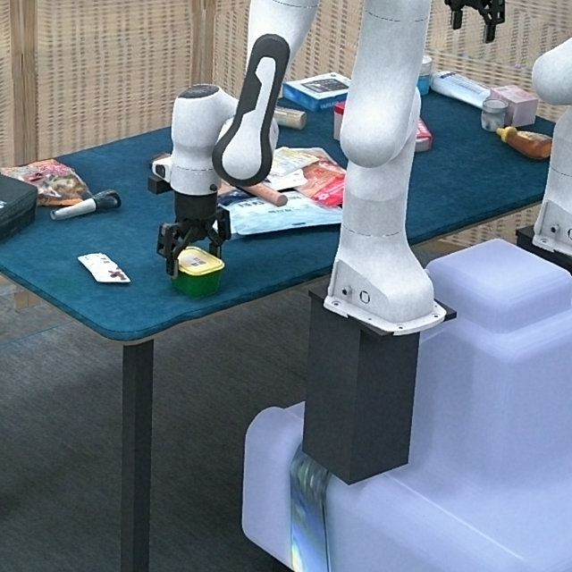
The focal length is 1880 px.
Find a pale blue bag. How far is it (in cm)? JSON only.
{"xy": [284, 216], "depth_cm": 357.3}
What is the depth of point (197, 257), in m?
3.31
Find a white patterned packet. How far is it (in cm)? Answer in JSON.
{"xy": [109, 274], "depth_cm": 331.9}
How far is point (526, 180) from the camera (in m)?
3.84
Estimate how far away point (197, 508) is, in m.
4.06
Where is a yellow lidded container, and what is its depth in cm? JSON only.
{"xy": [184, 281], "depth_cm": 328.5}
